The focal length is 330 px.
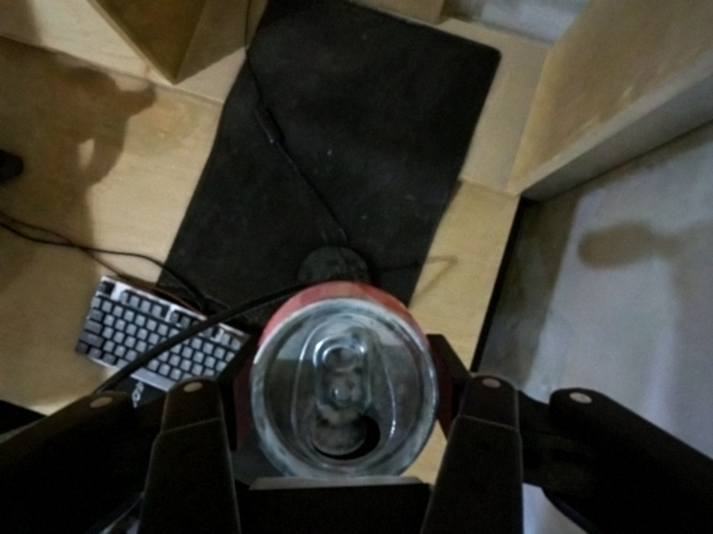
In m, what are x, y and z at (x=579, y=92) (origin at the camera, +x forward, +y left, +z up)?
(0.390, -0.265, 0.207)

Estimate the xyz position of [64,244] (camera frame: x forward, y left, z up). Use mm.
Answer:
(545, 484, 38)

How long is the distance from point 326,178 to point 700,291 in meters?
0.649

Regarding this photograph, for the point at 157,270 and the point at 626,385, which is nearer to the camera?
the point at 157,270

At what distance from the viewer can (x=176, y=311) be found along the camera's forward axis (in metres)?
0.511

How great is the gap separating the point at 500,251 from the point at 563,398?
1.670 feet

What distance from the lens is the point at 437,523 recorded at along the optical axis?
0.042 metres

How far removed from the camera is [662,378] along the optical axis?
0.562 metres

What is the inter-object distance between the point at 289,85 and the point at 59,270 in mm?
490

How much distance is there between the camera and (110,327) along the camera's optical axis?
51.1 cm

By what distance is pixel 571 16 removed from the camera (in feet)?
1.711

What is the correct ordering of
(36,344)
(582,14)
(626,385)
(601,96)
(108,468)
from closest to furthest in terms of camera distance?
1. (108,468)
2. (601,96)
3. (582,14)
4. (36,344)
5. (626,385)

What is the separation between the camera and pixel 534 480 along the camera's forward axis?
7.7 centimetres

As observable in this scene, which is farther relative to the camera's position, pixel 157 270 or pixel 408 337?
pixel 157 270

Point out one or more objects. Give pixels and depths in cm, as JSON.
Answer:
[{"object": "black desk mat", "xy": [398, 154], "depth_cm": 53.3}, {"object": "black inline cable module", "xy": [267, 127], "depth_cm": 52.8}]

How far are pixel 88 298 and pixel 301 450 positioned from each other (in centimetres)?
61.9

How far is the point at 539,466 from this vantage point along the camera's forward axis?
0.076m

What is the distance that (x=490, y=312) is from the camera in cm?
129.6
